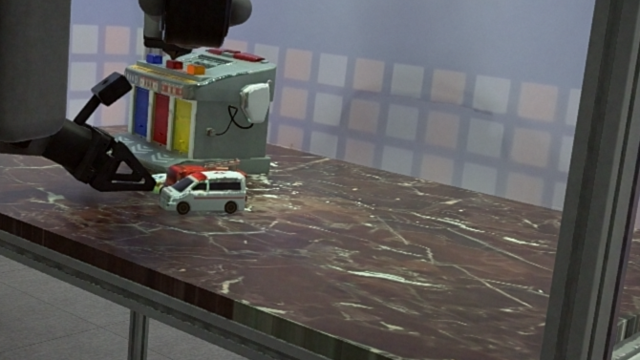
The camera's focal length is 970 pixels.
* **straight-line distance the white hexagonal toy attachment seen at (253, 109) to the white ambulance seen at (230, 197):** 0.26 m
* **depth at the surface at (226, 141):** 1.46 m
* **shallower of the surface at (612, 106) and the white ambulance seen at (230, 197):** the surface at (612, 106)
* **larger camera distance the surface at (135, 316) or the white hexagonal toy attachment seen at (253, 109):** the surface at (135, 316)
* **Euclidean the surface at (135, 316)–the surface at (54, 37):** 1.23 m
